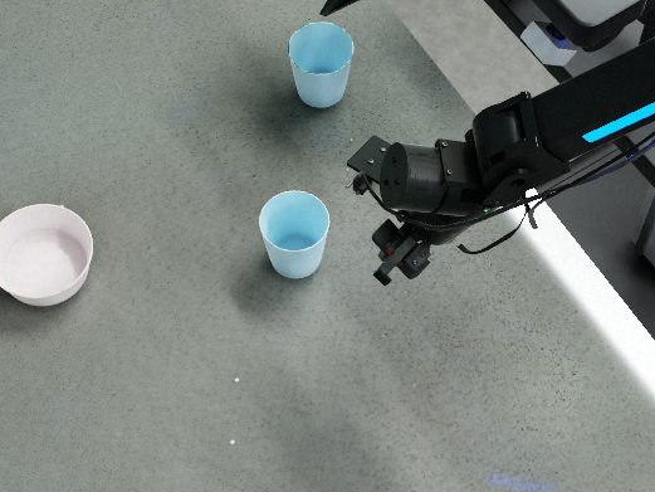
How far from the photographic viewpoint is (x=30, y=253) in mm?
1651

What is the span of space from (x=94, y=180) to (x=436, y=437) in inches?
20.44

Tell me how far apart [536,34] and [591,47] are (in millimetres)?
58

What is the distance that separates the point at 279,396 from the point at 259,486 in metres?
0.106

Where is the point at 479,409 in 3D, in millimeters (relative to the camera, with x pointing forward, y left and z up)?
(1559, -167, -180)

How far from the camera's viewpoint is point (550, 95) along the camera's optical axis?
123.7cm

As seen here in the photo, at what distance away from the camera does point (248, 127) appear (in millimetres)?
1743

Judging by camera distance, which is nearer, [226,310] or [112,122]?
[226,310]

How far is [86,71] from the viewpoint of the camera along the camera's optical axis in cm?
178.6

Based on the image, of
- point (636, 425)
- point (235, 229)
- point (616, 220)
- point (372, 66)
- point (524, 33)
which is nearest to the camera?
point (524, 33)

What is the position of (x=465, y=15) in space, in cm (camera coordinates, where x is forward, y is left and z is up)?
(283.7, -27.5, 45.9)

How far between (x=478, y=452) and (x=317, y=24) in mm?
553

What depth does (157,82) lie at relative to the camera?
1.777 meters

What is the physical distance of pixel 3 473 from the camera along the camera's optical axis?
4.995 feet

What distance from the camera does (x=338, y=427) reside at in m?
1.549

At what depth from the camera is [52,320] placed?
1.614m

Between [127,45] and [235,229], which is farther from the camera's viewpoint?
[127,45]

